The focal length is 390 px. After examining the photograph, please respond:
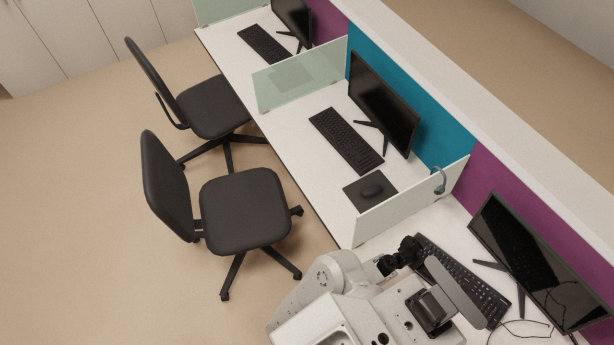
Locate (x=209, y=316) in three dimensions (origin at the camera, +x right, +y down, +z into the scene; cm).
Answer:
(-56.6, 84.0, 230.1)

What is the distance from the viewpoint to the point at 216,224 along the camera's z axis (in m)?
2.089

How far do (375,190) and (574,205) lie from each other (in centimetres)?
90.3

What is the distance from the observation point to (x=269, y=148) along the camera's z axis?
2979 millimetres

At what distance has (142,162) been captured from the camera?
5.331ft

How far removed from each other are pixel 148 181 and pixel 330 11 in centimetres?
129.0

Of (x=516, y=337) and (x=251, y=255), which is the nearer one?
(x=516, y=337)

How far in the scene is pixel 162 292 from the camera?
2388 mm

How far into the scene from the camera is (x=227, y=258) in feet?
8.198

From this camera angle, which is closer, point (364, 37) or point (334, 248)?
point (364, 37)

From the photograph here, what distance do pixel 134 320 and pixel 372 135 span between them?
5.675 feet

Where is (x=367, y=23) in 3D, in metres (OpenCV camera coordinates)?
(0.394, -0.976, 2.586)

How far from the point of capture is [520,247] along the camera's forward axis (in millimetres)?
1412

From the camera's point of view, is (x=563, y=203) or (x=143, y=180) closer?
(x=143, y=180)

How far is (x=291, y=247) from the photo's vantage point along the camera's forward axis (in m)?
2.525

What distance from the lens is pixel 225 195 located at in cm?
218.6

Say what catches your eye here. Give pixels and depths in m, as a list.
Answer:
- office chair (227, 204): 2.152 m
- black monitor (499, 230): 1.479 m
- black keyboard (336, 124): 2.081 m

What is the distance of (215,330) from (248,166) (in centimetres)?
114.0
